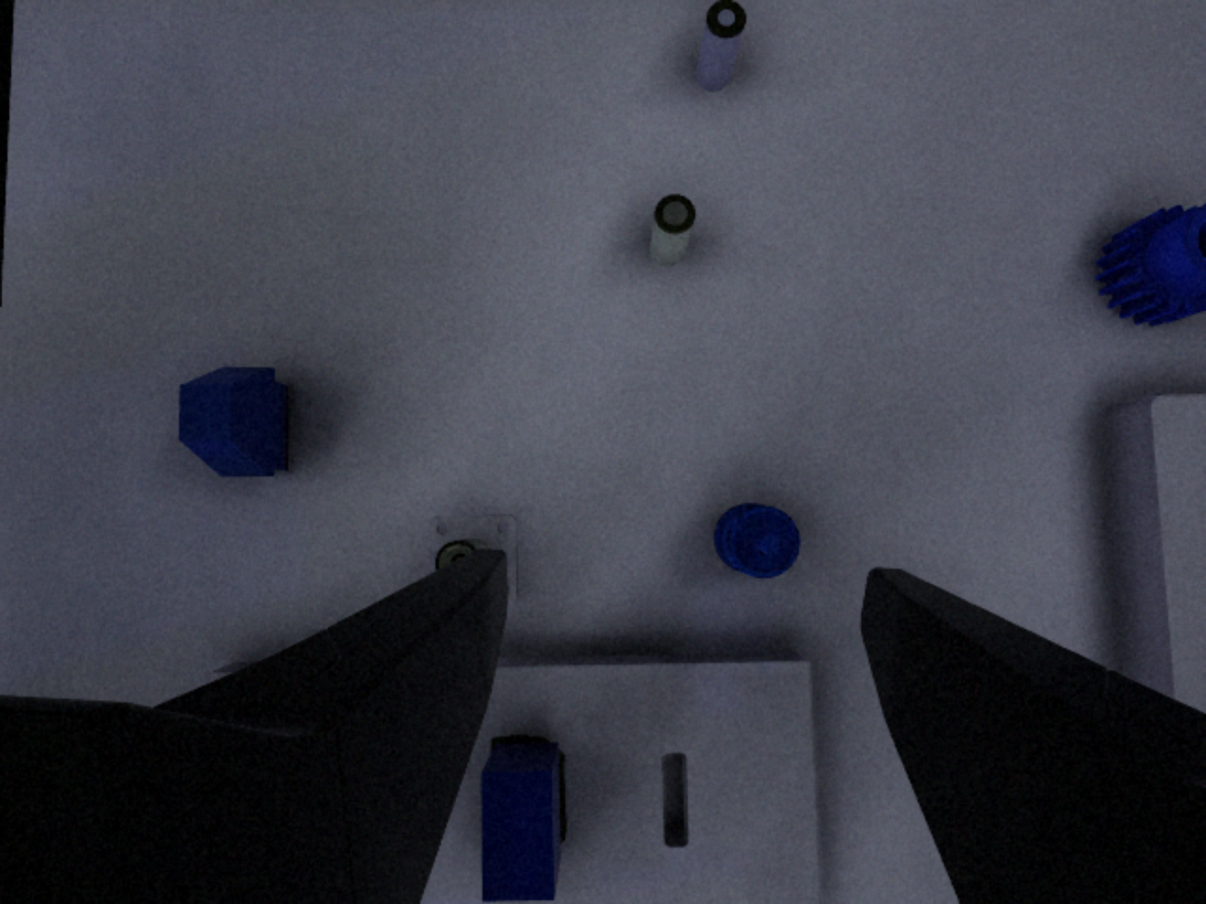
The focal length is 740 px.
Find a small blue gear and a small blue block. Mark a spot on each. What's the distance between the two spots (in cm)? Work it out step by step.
Small blue gear: pixel (1133, 275), depth ≈ 14.4 cm
Small blue block: pixel (228, 432), depth ≈ 12.8 cm
Gap across the image ≈ 17.2 cm
Depth gap = 14.4 − 12.8 = 1.6 cm
Total distance = √(gap across the image² + depth gap²) = √(17.2² + 1.6²) = 17.3 cm
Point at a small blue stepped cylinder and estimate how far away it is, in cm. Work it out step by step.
Pixel: (762, 532)
Opposite edges: (745, 574), (768, 506)
Size in the image = √((768 − 745)² + (574 − 506)²) = 72 px
True size ≈ 1.3 cm
Distance = focal length × true size / size in the image = 740 × 1.3 / 72 = 13.4 cm
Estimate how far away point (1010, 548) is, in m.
0.150
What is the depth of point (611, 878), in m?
0.138
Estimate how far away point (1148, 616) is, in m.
0.141
